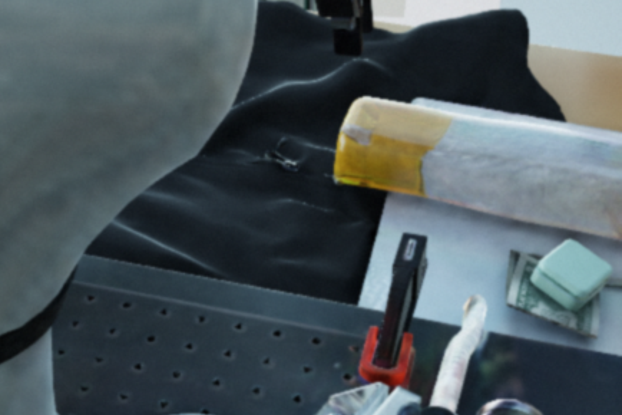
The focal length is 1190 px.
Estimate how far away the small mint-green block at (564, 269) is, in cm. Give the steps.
Actual size ≈ 4.5 cm
Edge pixels: (546, 256), (596, 292)
Size in pixels = √((596 - 546)² + (292 - 256)²) = 62 px
Distance from the camera = focal length · actual size / size in pixels = 1190 · 4.5 / 62 = 86.4 cm
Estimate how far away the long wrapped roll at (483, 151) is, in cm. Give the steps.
Actual size ≈ 7.5 cm
Edge pixels: (472, 209), (490, 119)
Size in pixels = √((490 - 472)² + (209 - 119)²) = 92 px
Distance from the camera = focal length · actual size / size in pixels = 1190 · 7.5 / 92 = 97.0 cm
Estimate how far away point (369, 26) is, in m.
0.953
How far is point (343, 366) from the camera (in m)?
0.735
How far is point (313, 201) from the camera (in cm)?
100.0
